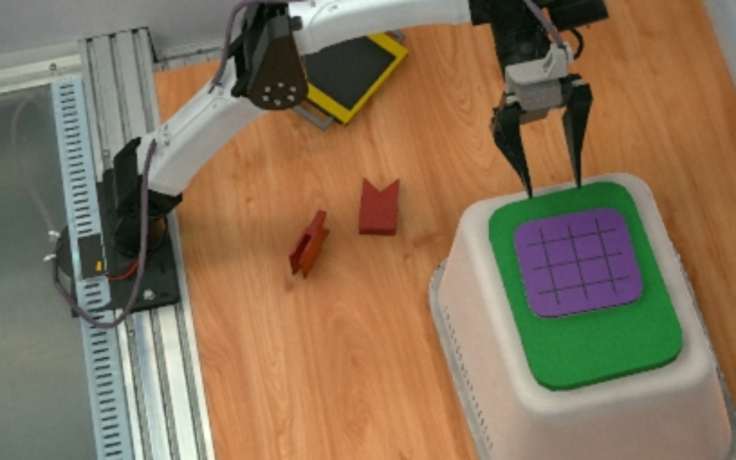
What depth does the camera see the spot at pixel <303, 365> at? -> ~6.8 feet
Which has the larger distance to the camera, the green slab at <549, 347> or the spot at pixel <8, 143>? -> the spot at pixel <8, 143>
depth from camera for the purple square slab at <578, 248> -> ~6.3 feet
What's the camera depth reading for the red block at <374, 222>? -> ~7.0 feet
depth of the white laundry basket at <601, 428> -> ~6.1 feet
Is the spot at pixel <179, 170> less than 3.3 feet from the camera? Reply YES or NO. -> NO
